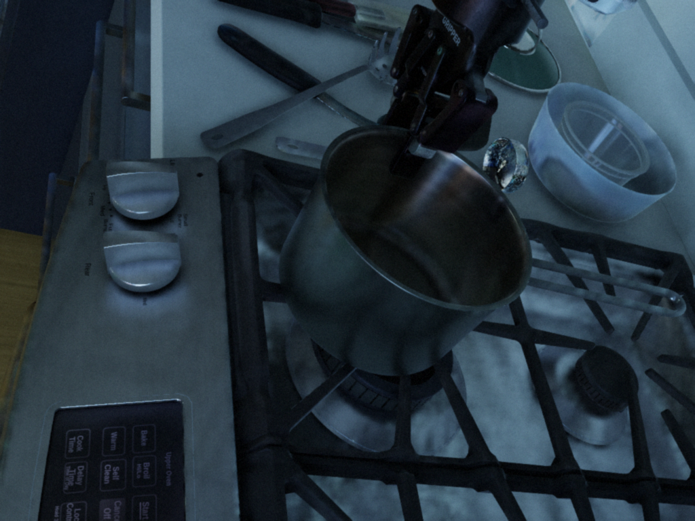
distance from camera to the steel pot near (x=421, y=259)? That's 743 millimeters.
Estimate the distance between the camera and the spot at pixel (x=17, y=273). I'd say 1703 millimeters.
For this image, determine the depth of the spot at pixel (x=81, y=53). The camera is 1458 millimeters from the spot at pixel (x=81, y=53).
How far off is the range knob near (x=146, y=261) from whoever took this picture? Roughly 644 millimeters.
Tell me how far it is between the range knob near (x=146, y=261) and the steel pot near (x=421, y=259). My estimate is 230 millimeters.
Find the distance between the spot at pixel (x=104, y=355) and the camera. Somewhere near 609 millimeters.
